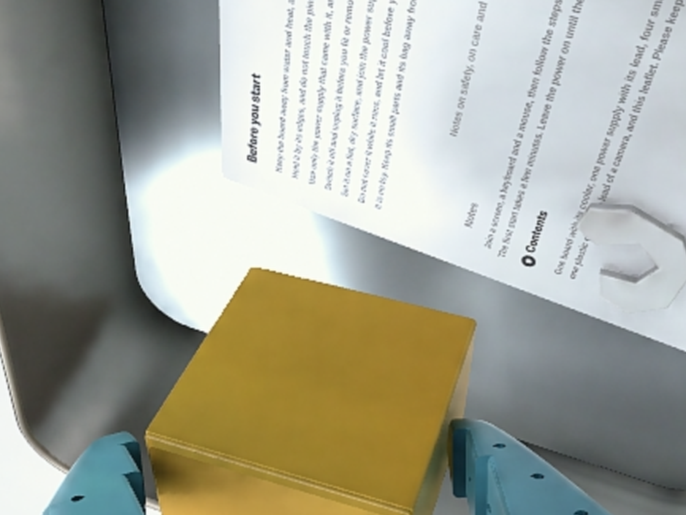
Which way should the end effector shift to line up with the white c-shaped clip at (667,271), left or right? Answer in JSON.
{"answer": "right"}

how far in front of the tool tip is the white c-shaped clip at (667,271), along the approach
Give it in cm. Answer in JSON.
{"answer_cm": 5.3}

